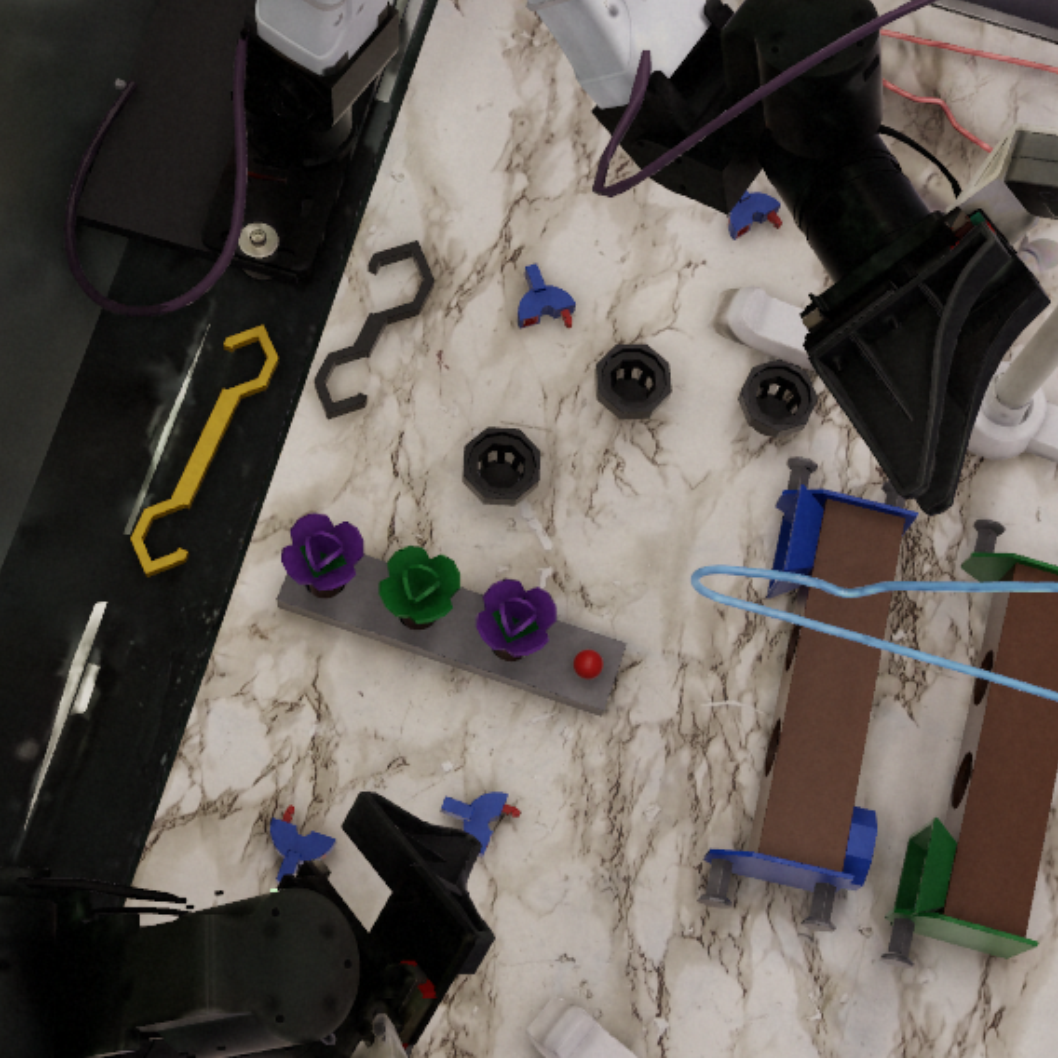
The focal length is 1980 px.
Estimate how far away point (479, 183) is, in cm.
129.5
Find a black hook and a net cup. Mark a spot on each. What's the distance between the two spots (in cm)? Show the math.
Black hook: pixel (351, 403), depth ≈ 122.0 cm
Net cup: pixel (488, 490), depth ≈ 119.0 cm
Difference across the image ≈ 10.4 cm
Depth difference = 122.0 - 119.0 = 3.0 cm
Distance = √(difference across the image² + depth difference²) = √(10.4² + 3.0²) = 10.8 cm
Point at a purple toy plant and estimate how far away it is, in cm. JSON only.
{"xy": [311, 559], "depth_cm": 111.9}
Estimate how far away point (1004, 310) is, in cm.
93.4
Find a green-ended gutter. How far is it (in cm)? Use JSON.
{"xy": [997, 848], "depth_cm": 115.2}
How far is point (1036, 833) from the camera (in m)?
1.159
